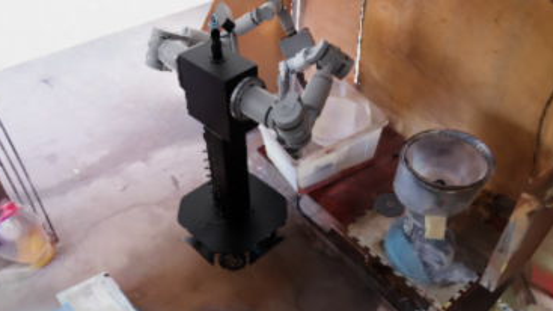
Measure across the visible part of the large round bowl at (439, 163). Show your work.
Physical size ≈ 19.4 cm
Opposite edges: (446, 135), (446, 186)
Size in the image = 186 − 135 = 51 px
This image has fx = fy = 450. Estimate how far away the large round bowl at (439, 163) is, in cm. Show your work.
Distance from the camera = focal length × physical size / size in the image = 450 × 19.4 / 51 = 171.2 cm
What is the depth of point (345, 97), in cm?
246.8
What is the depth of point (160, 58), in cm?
196.2
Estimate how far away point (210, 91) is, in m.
1.743
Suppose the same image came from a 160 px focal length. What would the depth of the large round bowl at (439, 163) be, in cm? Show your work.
Distance from the camera = focal length × physical size / size in the image = 160 × 19.4 / 51 = 60.9 cm
